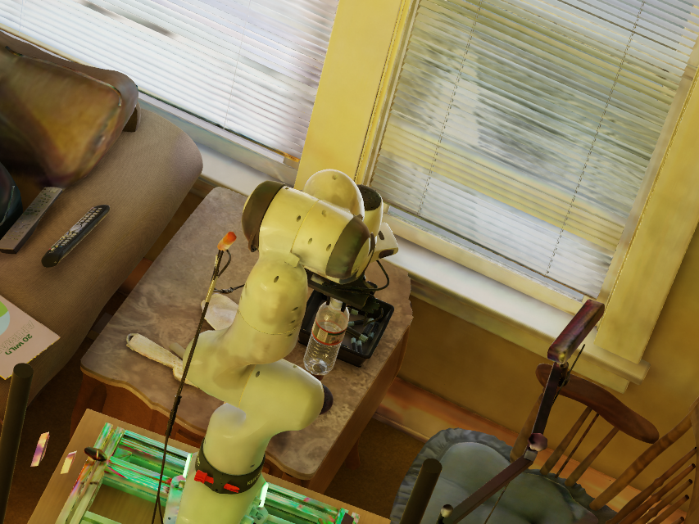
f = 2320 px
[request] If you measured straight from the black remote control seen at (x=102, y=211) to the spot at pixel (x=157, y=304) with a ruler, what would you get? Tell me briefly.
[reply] Roughly 0.24 metres in a straight line.
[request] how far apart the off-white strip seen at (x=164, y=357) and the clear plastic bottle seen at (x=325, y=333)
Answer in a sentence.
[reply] My estimate is 0.39 metres.
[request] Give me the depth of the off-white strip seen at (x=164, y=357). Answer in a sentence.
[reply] The off-white strip seen at (x=164, y=357) sits about 4.71 metres away.
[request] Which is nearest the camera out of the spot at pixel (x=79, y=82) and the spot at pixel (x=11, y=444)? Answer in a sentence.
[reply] I'd say the spot at pixel (x=11, y=444).
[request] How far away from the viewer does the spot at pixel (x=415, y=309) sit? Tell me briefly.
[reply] About 5.25 metres from the camera.
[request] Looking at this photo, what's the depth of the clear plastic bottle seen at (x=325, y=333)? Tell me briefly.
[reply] About 4.51 metres from the camera.
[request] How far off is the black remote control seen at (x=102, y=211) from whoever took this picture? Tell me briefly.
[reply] Around 4.71 metres.
